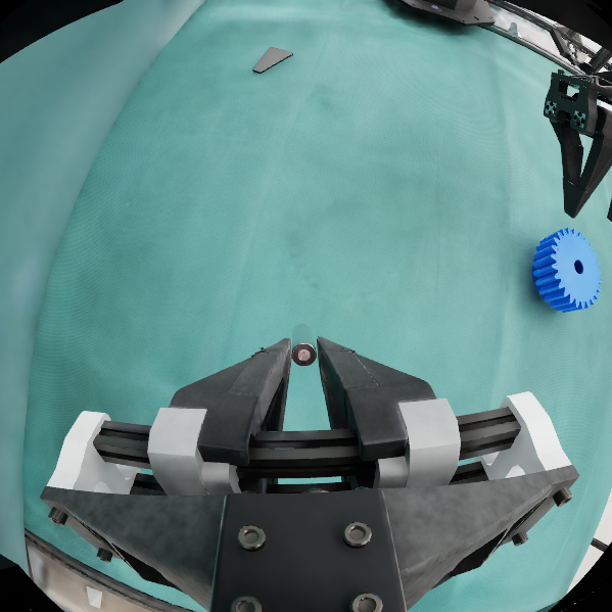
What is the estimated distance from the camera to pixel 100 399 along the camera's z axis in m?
0.253

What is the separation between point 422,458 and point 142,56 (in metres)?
0.498

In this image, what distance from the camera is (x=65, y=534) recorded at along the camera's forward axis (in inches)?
8.90

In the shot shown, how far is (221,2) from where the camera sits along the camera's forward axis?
13.25 inches

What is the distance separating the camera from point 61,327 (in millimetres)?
263

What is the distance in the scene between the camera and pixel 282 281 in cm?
27.0

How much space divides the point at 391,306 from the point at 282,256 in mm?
103

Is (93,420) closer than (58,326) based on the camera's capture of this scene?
Yes

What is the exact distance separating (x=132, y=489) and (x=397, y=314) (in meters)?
0.233

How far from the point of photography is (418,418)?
0.074 metres

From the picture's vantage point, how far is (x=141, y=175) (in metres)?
0.286

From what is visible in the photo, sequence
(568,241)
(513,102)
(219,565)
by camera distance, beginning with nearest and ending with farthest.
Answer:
(219,565) → (568,241) → (513,102)

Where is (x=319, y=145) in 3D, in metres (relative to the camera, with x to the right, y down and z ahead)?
(0.013, -0.159, 0.290)

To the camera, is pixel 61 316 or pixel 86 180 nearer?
pixel 61 316

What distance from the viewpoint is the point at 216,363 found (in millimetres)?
260

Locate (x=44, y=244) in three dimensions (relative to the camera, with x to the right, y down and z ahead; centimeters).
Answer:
(-27.8, -6.3, 25.6)

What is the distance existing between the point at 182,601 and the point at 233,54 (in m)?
0.632
